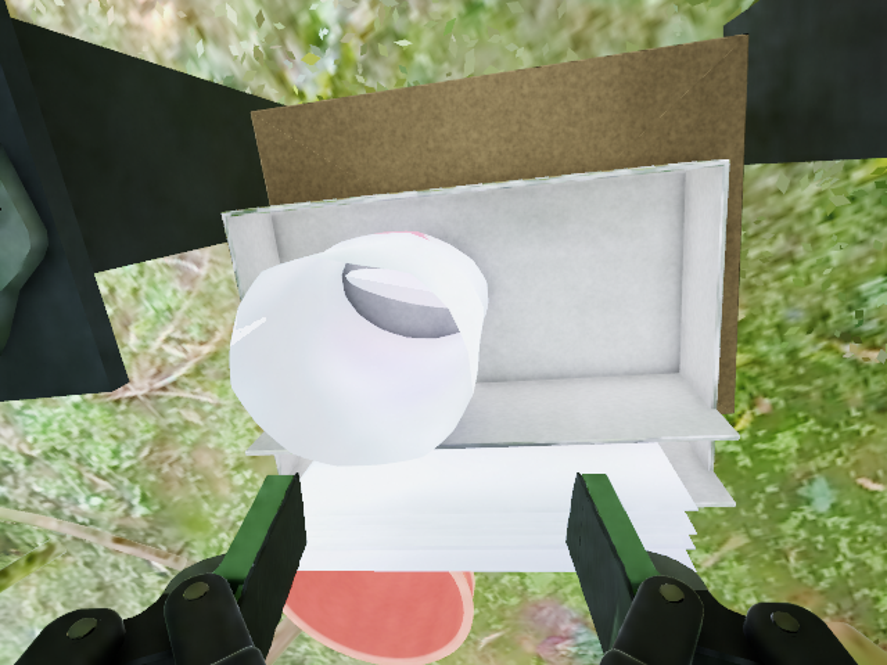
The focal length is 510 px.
sideways move to pixel (327, 371) (cm; positive means right): -6.0
pixel (606, 90) above/below tool axis (wrist cam) (cm; count up as positive): 13.3
pixel (29, 266) left-right relation to gripper: left
the white paper bag at (394, 414) fingertip range (cm): 10.5
forward gap from the fingertips along the tool axis to pixel (327, 371) (cm): 12.2
pixel (606, 90) left/right from fingers (cm; count right as positive): 9.6
pixel (606, 90) depth along approach from fingertips (cm): 19.5
